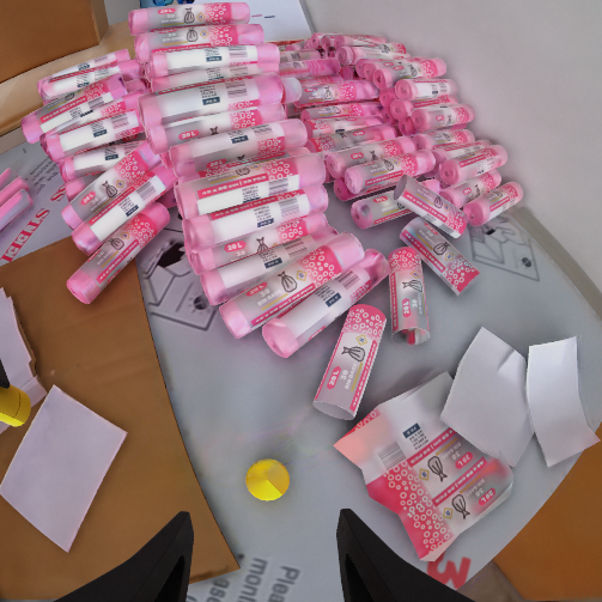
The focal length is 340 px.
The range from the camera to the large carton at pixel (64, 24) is 49cm.
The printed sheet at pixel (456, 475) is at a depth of 20cm.
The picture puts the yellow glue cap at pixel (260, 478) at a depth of 18cm.
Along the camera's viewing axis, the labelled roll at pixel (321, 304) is 25cm out.
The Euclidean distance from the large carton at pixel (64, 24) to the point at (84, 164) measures 69cm.
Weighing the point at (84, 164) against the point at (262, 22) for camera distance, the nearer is the point at (84, 164).
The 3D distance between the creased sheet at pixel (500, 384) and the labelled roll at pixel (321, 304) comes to 16cm.
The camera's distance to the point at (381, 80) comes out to 36cm.
